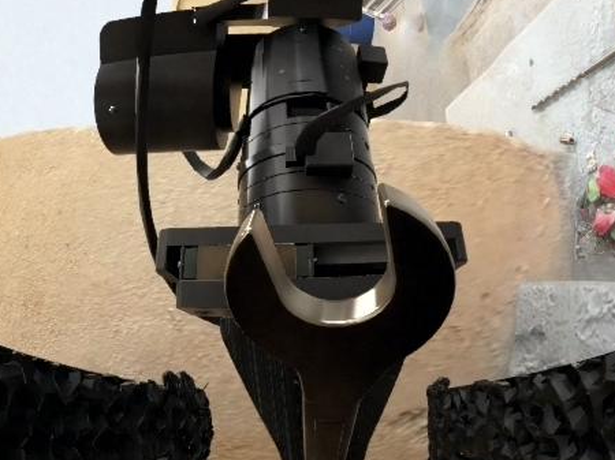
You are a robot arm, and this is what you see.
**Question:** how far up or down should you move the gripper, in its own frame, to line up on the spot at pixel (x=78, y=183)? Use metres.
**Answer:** up: 0.115

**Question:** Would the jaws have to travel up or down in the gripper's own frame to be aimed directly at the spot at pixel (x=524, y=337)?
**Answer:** down

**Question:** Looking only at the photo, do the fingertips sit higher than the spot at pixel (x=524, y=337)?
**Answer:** no

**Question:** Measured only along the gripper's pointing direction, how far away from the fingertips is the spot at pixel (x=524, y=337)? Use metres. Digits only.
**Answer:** 0.251

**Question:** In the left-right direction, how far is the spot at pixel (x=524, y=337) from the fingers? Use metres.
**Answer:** right: 0.220

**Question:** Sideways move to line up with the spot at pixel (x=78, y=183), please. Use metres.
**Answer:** left: 0.250

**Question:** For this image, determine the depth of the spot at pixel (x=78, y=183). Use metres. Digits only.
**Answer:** 0.300

